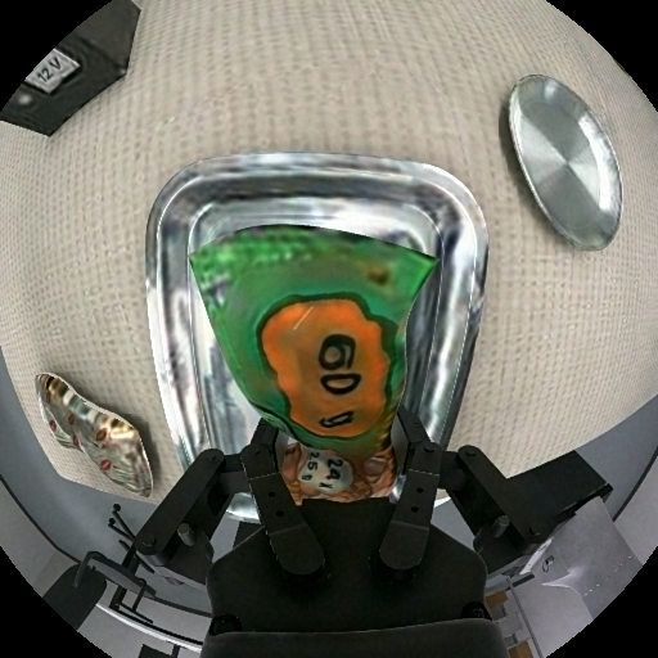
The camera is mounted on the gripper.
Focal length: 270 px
**Question:** Let me know the depth of the round plate located at (567,177). No need to be exact.
**Answer:** Approximately 13 cm

**Question:** Where along the depth axis is the spot at pixel (550,171), counting from the camera? No need to be exact.
**Answer:** Approximately 13 cm

**Question:** is the green orange chip bag located at (278,315) closer than 5 cm to the camera
Return a boolean.
**Answer:** False

**Question:** What distance separates the round plate located at (567,177) from the green orange chip bag located at (278,315)? No need to be exact.
**Answer:** Approximately 23 cm

**Question:** From this vantage point, how far off is the spot at pixel (319,527)? No need to be exact.
**Answer:** Approximately 7 cm

**Question:** Is the spot at pixel (222,210) nearer the camera than the spot at pixel (327,310), or is it the reverse?
**Answer:** The spot at pixel (327,310)

**Question:** The spot at pixel (312,289) is it farther from camera than the spot at pixel (413,210)? Return a boolean.
**Answer:** False

